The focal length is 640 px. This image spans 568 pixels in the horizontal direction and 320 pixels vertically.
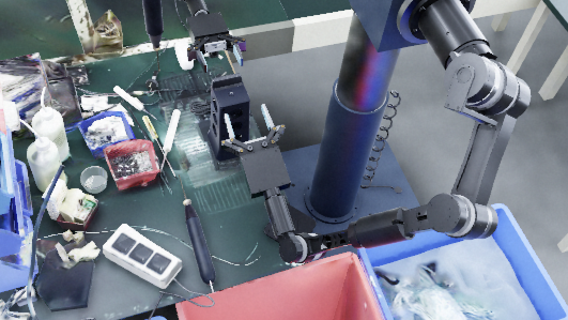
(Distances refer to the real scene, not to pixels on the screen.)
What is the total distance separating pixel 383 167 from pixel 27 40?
1.249 metres

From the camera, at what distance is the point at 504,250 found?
1804 millimetres

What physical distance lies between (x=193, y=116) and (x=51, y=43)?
20.08 inches

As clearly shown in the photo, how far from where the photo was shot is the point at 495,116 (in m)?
1.182

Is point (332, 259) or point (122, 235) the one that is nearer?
point (122, 235)

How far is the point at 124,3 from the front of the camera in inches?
79.47

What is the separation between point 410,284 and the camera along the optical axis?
1.709 m

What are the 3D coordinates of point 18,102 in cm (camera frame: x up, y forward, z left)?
(14.2, 158.3, 65.3)

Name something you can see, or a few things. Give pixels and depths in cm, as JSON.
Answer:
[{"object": "small red parts bin", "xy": [139, 146], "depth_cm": 165.3}, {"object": "off-white scrap", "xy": [89, 250], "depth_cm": 148.0}, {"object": "white power strip", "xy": [143, 252], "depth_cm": 146.6}]

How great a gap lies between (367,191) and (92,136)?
98.8 centimetres

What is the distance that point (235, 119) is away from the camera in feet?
5.161

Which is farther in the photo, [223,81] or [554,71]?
[554,71]

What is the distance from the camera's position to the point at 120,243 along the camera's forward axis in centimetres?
147.4

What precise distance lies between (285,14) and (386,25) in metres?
0.804

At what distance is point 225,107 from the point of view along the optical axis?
1.522 m

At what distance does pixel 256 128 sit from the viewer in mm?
1750

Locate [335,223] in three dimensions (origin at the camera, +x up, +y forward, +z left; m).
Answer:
(-0.213, 2.143, -0.173)

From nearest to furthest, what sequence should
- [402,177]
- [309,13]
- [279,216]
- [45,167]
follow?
[279,216], [45,167], [309,13], [402,177]
